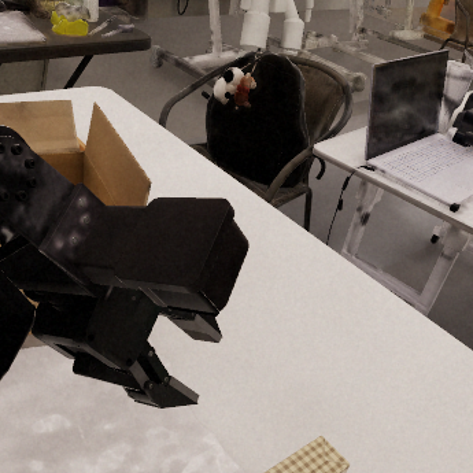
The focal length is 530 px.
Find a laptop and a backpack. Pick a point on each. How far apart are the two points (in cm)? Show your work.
Laptop: pixel (462, 173), depth ≈ 132.4 cm
Backpack: pixel (241, 110), depth ≈ 162.1 cm
Offset across the image ≈ 58.9 cm
Depth offset = 162.1 - 132.4 = 29.7 cm
Straight-line distance = √(offset across the image² + depth offset²) = √(58.9² + 29.7²) = 66.0 cm
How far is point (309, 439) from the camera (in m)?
0.520
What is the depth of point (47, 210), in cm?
24.9
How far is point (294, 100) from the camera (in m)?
1.571
